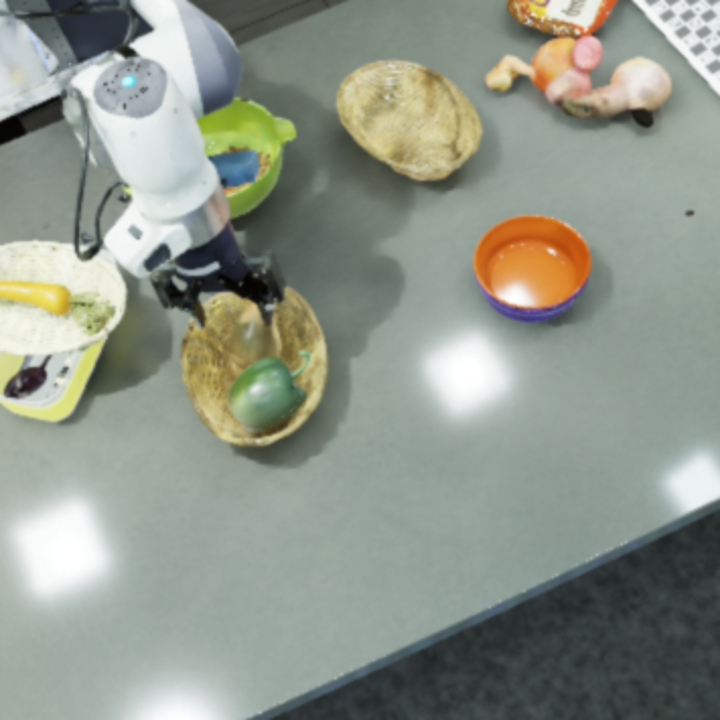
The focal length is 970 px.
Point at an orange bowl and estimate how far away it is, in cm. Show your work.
Location: (542, 280)
Opposite edges: (472, 262), (589, 262)
Span in pixels = 589 - 472 = 117 px
Real span ≈ 14.0 cm
Depth = focal length * real span / span in pixels = 970 * 14.0 / 117 = 116.1 cm
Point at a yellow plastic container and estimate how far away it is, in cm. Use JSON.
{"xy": [76, 378], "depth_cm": 121.9}
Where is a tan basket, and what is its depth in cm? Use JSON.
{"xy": [372, 126], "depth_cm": 140.6}
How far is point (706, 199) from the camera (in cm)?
125.9
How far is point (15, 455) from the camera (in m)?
1.225
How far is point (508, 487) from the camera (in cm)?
110.3
